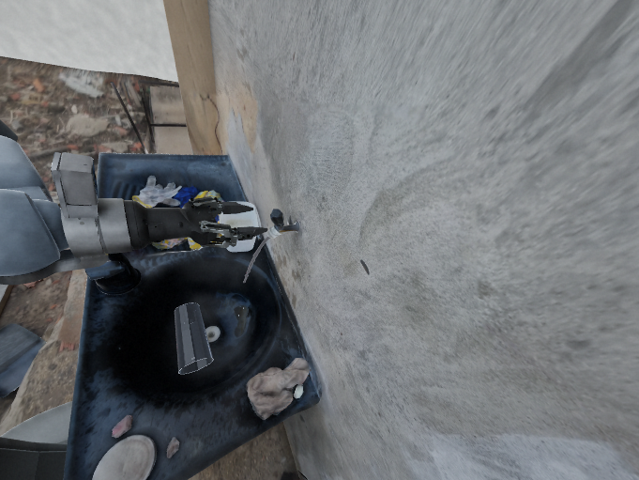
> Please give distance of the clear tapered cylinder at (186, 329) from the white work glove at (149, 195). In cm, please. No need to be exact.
60 centimeters
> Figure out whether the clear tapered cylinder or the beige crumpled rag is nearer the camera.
the beige crumpled rag
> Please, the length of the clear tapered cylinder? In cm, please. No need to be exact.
22 centimeters
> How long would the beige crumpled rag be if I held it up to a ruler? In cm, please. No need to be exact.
15 centimeters
